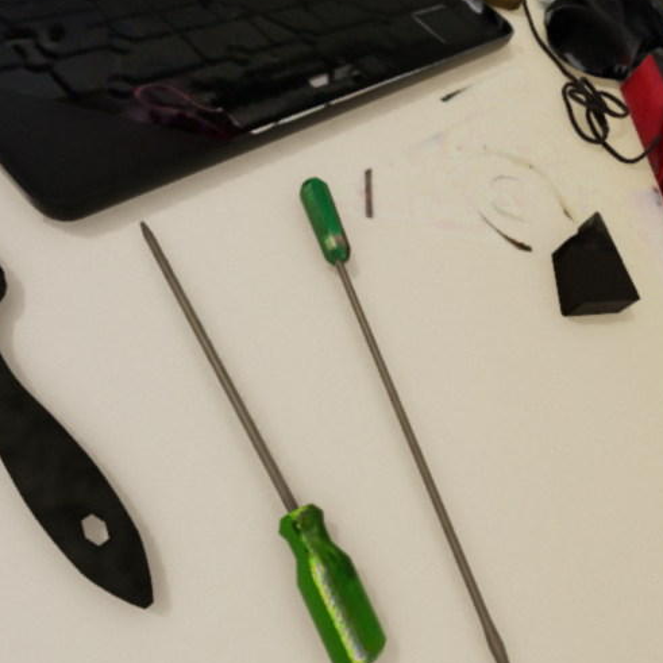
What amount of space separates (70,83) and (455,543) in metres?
0.287

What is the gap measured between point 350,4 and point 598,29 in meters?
0.239

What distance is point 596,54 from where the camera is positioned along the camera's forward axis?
0.450m

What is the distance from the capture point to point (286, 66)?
1.014 ft

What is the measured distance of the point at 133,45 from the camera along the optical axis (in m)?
0.273

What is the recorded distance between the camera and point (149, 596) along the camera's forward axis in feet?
0.440

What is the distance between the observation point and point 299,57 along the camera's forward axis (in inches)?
12.54

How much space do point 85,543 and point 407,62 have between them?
0.361 metres

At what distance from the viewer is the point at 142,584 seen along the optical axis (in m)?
0.135

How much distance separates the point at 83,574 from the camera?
0.433 feet

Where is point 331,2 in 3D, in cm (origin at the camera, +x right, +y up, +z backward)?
(-0.7, 23.0, -36.8)

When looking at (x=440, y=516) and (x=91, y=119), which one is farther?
(x=91, y=119)

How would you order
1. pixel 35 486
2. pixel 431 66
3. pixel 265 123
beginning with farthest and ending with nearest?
pixel 431 66
pixel 265 123
pixel 35 486

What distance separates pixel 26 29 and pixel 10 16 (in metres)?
0.011

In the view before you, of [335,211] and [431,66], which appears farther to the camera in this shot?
[431,66]

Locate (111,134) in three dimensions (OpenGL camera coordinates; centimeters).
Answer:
(-11.3, 9.1, -23.3)

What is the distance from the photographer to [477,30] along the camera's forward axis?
1.378 feet
